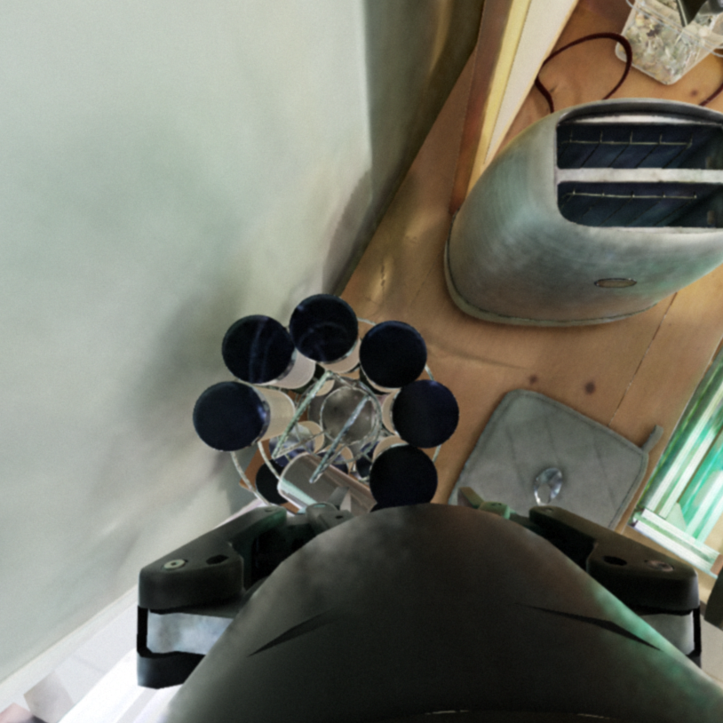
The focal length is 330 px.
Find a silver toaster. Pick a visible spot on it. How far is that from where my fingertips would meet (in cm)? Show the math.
Where the fingertips would meet: at (403, 506), depth ≈ 18.7 cm
Silver toaster: at (630, 218), depth ≈ 33.6 cm
Ahead = object depth − fingertip depth = 33.6 − 18.7 = 14.9 cm
Right of the fingertips ≈ 23.6 cm
Down from the fingertips ≈ -24.0 cm
Straight-line distance = √(ahead² + right² + down²) = √(14.9² + 23.6² + (-24.0)²) = 36.8 cm
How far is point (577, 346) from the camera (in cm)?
45.3
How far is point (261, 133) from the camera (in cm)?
20.9
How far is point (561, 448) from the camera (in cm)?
43.9
